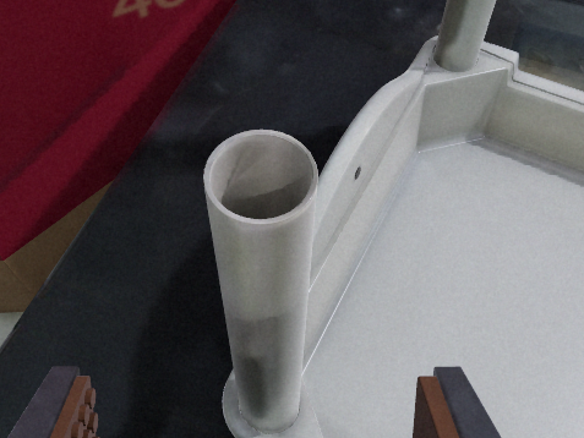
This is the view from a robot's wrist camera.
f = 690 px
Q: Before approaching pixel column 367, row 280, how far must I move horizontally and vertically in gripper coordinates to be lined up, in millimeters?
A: right: 60 millimeters, down: 118 millimeters
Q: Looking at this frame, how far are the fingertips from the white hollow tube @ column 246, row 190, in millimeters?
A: approx. 73 millimeters
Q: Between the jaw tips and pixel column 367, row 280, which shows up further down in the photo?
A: the jaw tips
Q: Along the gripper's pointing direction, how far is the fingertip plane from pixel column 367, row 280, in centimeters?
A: approx. 26.0 centimeters
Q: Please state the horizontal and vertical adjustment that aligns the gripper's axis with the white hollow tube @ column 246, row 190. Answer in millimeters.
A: left: 4 millimeters, up: 13 millimeters
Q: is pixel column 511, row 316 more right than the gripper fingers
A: yes
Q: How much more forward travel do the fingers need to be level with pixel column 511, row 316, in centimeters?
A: approx. 24.2 centimeters
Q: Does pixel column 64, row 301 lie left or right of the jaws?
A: left
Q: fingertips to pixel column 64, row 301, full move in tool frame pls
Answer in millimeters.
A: left: 127 millimeters, down: 144 millimeters, forward: 281 millimeters
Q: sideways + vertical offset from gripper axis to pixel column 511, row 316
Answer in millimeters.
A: right: 140 millimeters, down: 130 millimeters
